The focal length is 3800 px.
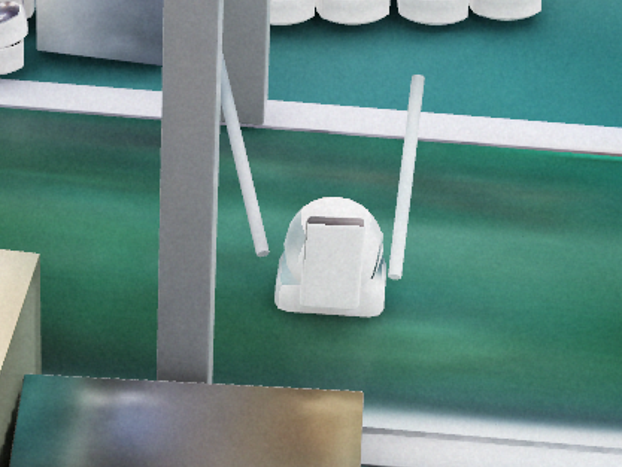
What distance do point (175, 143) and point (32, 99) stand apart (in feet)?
1.969

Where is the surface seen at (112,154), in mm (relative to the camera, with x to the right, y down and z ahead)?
(-178, -71, 3399)

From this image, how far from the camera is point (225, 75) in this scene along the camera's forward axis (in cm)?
329.0

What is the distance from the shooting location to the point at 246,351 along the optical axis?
10.362 feet

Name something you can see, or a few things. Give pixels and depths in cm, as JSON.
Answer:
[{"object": "small carton", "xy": [152, 451], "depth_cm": 292.5}]

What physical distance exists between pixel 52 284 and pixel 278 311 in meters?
0.193

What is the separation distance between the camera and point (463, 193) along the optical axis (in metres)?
3.369

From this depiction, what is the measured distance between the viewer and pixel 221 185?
11.038ft

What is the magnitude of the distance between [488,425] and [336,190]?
0.357 m

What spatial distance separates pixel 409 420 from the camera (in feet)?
10.153

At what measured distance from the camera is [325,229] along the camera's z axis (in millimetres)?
3136

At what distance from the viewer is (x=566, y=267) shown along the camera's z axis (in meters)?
3.273

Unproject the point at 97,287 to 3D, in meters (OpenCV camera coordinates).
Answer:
(-0.181, 0.046, 3.219)

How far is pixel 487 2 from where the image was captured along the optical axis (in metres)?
3.575
